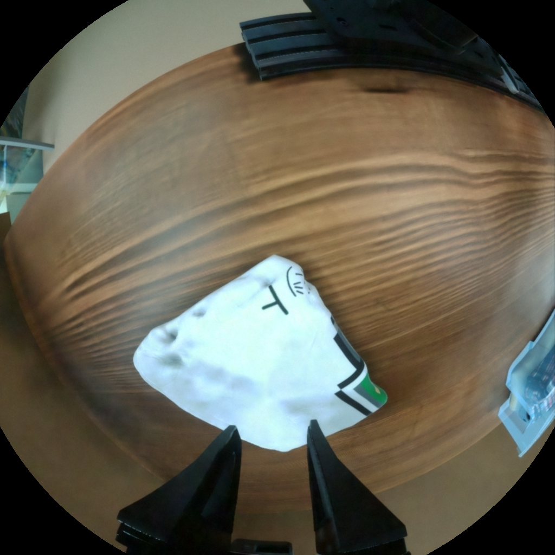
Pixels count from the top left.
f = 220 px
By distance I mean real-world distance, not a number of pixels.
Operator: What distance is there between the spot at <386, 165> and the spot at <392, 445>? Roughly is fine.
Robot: 14 inches
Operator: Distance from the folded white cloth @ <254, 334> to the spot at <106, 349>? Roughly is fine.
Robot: 7 inches
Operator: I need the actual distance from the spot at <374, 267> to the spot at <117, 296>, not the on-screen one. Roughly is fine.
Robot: 8 inches
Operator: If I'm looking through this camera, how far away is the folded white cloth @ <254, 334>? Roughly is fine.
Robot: 5 inches
